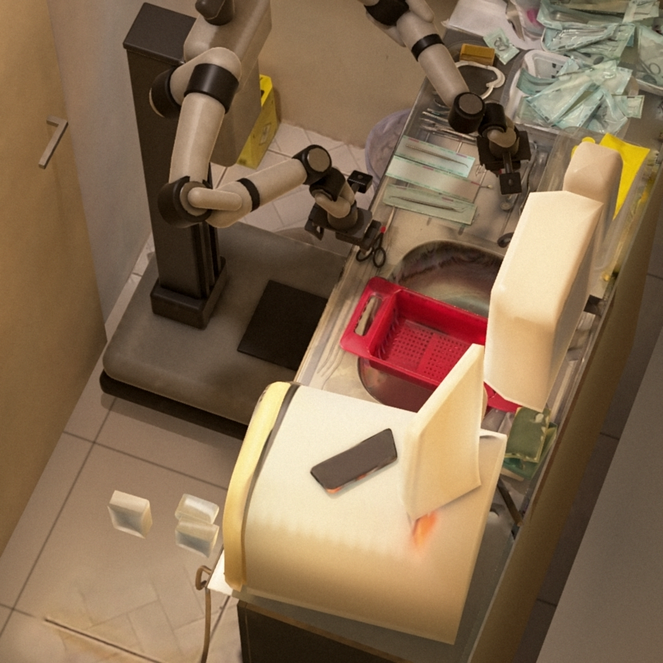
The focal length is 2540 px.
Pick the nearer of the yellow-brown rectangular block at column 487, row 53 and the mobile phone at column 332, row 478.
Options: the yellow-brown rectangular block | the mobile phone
the mobile phone
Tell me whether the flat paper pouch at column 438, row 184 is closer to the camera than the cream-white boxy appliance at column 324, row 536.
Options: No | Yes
No
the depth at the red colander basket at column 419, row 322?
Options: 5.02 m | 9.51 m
5.02 m
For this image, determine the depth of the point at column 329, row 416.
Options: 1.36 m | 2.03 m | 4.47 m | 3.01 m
4.47 m
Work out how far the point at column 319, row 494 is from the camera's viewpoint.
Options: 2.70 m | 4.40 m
4.40 m
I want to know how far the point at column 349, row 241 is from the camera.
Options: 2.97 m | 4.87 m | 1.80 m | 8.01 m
4.87 m
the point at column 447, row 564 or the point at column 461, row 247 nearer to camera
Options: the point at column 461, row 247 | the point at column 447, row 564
the point at column 447, row 564
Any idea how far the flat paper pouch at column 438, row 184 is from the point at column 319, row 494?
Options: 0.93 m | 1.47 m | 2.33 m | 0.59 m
0.93 m
